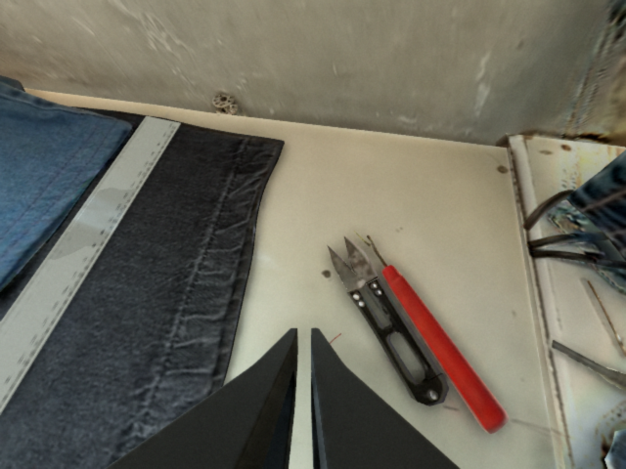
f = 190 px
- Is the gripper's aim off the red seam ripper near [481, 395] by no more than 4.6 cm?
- No.
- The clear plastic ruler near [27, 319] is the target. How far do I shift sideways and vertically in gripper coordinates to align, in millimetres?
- In the gripper's frame, pointing the fingers straight at the clear plastic ruler near [27, 319] calls for a shift of 171 mm to the left and 12 mm down.
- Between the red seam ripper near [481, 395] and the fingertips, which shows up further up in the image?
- The fingertips are further up in the image.
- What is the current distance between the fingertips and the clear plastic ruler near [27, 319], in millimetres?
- Something like 175 mm.
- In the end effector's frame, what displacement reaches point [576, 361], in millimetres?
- In the end effector's own frame, reaching point [576, 361] takes a move of 158 mm to the right, 34 mm down and 27 mm forward.
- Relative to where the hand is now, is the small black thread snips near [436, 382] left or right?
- The answer is right.
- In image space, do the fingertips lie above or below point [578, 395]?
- In the picture, the fingertips are above point [578, 395].
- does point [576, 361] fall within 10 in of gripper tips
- Yes.
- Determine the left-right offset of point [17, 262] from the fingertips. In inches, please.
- Roughly 7.6 in to the left.
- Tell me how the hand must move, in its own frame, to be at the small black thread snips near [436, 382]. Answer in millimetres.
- Using the gripper's own axes, the move from the fingertips to the small black thread snips near [436, 382] is 72 mm to the right, 41 mm down and 20 mm forward.
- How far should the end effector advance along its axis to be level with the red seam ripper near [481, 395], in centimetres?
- The red seam ripper near [481, 395] is 1.4 cm ahead.
